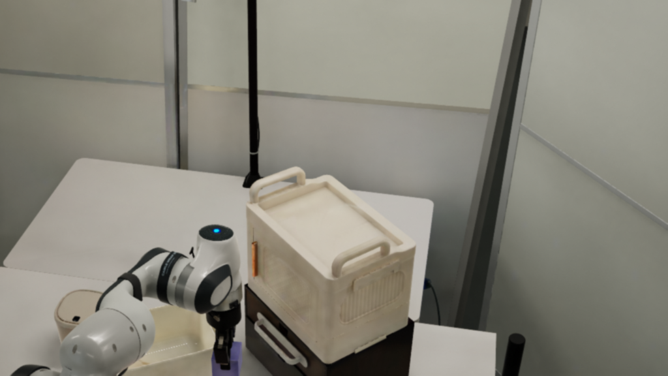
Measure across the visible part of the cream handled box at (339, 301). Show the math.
True span: about 40.1 cm
Edge pixels: (248, 282), (408, 317)
Apparent span = sqrt((408 - 248)^2 + (317 - 282)^2) = 164 px
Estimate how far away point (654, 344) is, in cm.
263.5
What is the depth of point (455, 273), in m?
3.313
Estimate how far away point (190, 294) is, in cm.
182.8
